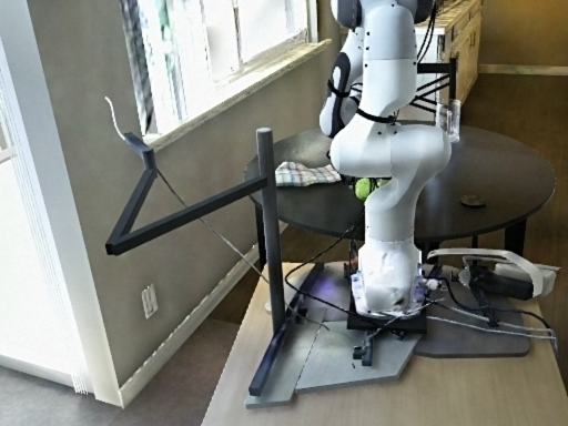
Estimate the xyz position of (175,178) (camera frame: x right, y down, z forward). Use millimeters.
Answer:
(-418, -135, 2341)

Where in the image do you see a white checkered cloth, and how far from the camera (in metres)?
(282, 173), 2.038 metres

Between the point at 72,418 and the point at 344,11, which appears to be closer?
the point at 344,11

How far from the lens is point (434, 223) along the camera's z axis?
1731mm

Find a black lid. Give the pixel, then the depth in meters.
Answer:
[479, 200], 1.828 meters

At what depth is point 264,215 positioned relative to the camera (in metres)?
1.22

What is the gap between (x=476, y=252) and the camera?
1379 mm

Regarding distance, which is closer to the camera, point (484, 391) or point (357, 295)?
point (484, 391)

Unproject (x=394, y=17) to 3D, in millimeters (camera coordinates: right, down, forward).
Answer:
(218, -387, 1197)

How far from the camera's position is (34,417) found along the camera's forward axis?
7.203ft

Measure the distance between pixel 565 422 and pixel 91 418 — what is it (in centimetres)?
165.7

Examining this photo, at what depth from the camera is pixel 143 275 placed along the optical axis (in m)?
2.23

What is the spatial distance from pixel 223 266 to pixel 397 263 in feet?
5.10

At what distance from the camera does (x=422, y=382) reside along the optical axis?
1197 mm

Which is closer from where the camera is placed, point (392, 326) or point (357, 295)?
point (392, 326)

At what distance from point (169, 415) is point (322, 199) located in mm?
963

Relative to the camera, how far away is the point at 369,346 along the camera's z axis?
1257 mm

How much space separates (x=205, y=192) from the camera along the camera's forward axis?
2.56 meters

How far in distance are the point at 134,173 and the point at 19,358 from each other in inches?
36.97
